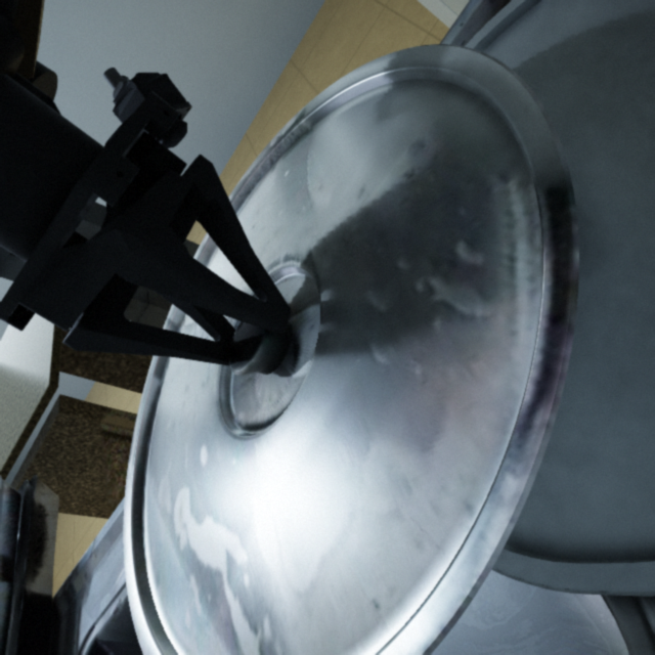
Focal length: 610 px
### Which is more close to camera, the spot at pixel <474, 99> or the spot at pixel <443, 454>? Answer in a sentence.
The closer one is the spot at pixel <443, 454>.

### Now determine: the spot at pixel <454, 437> or the spot at pixel <27, 48>, which is farther from the camera? Answer in a sentence.
The spot at pixel <27, 48> is deeper.

### please estimate depth for the spot at pixel <540, 244>
In centimetres, please. Tell me briefly.
Depth: 19.2 cm.

### Please tell me the depth of the spot at pixel <425, 384> as seen from the camera. In centimetres, please. Answer in a sentence.
It's 20.5 cm away.

### Does the spot at pixel <450, 230> sit beyond the 30 cm mark from the camera? Return a boolean.
False

### Based on this photo, what's the distance between the spot at pixel <443, 454> and the spot at pixel <27, 48>? In centimetres, please. Tell me briefly.
Around 57.0 cm.

